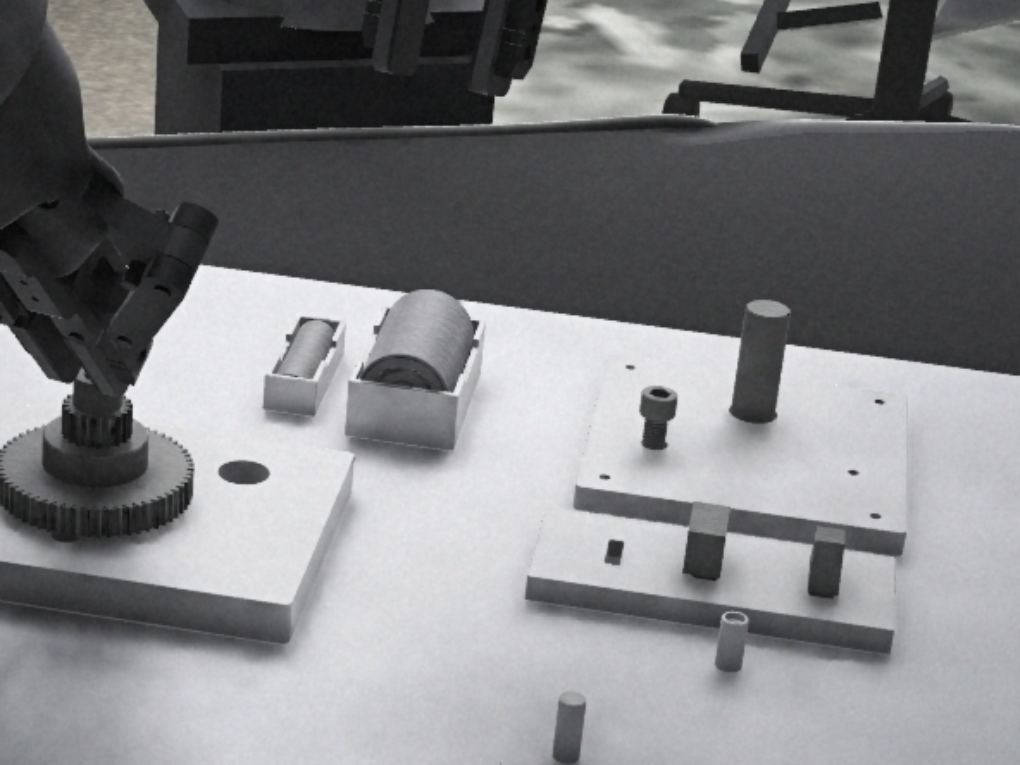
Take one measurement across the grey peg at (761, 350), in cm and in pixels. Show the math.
True size ~ 4.4 cm
Endpoints: (751, 423), (769, 300)
Size in the image = sqrt((769 - 751)**2 + (423 - 300)**2) = 124 px
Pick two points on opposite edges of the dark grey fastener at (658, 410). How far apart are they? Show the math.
True size ~ 2.2 cm
Endpoints: (658, 386), (658, 449)
Size in the image = 449 - 386 = 63 px
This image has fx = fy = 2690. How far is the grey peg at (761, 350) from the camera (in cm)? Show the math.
Depth = focal length * true size / size in the image = 2690 * 4.4 / 124 = 95.5 cm
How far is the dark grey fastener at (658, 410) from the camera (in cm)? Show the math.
Depth = focal length * true size / size in the image = 2690 * 2.2 / 63 = 93.9 cm
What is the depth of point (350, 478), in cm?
88.9
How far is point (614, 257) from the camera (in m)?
1.109
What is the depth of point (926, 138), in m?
1.265
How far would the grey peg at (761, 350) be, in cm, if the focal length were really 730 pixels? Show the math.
Depth = focal length * true size / size in the image = 730 * 4.4 / 124 = 25.9 cm
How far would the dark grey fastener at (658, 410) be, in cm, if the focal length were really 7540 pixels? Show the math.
Depth = focal length * true size / size in the image = 7540 * 2.2 / 63 = 263.3 cm
